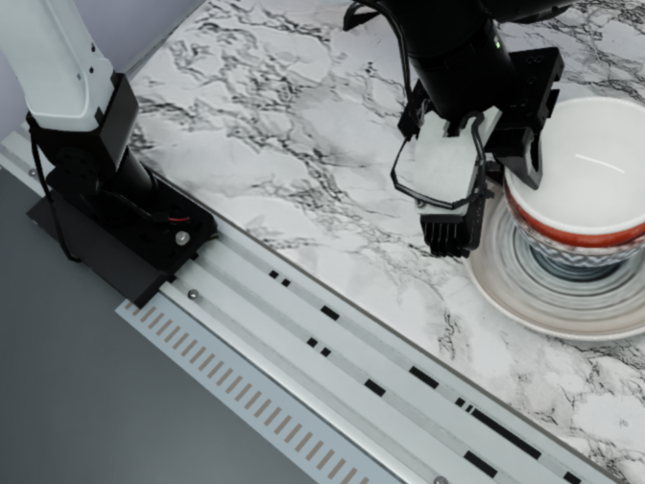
Need depth of the spot at pixel (553, 283) from the camera. Give it in m. 0.609
For this image, determine the depth of the spot at pixel (1, 397). Give it in m. 0.679
Distance of the spot at pixel (152, 214) relative to the spot at pixel (406, 288)? Give it in m. 0.253
distance from camera to the spot at pixel (98, 169)? Give it in m. 0.637
What's the distance to the spot at pixel (199, 56) from the camera position? Give it in m. 0.866
What depth does the camera see the spot at pixel (471, 401) at? Give it in m. 0.584
Given 0.4 m, is the spot at pixel (152, 214) nearer the camera than that? Yes or no? no
How far from the camera would you say the spot at pixel (406, 288) is? Give it in m. 0.646
